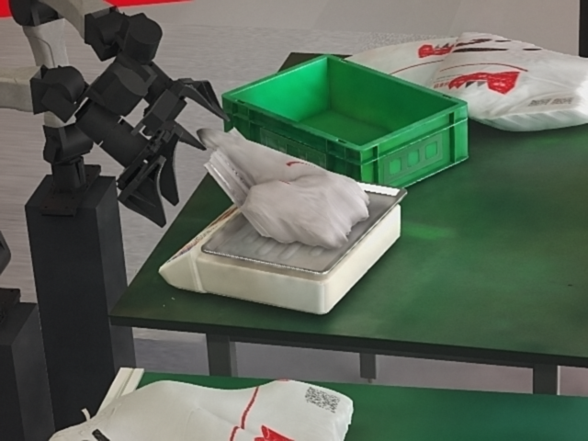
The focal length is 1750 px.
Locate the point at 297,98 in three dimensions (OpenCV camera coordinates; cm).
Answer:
(0.7, -24.7, 354.2)

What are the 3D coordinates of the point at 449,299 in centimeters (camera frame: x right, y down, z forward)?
(25.7, 13.1, 288.3)

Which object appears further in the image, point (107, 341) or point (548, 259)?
point (107, 341)

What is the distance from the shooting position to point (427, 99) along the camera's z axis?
337.8 cm

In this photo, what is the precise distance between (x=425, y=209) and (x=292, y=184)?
1.162ft

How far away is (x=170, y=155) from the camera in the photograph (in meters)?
2.737

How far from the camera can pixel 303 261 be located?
112.32 inches

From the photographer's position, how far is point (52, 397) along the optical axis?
3.484 meters

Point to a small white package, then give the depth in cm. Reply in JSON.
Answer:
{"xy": [306, 214], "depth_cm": 289.6}

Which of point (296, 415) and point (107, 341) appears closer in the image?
point (296, 415)

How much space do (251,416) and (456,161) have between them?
0.949 meters

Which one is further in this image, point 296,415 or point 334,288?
point 334,288

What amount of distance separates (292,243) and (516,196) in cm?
52.3

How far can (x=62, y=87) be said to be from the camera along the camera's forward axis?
2.639 metres

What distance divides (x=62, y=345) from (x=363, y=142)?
2.340 feet

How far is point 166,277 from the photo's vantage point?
9.657 ft

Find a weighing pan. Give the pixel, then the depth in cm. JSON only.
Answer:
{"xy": [243, 234], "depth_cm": 295.0}

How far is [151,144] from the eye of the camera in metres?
2.677

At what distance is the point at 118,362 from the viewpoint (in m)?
3.456
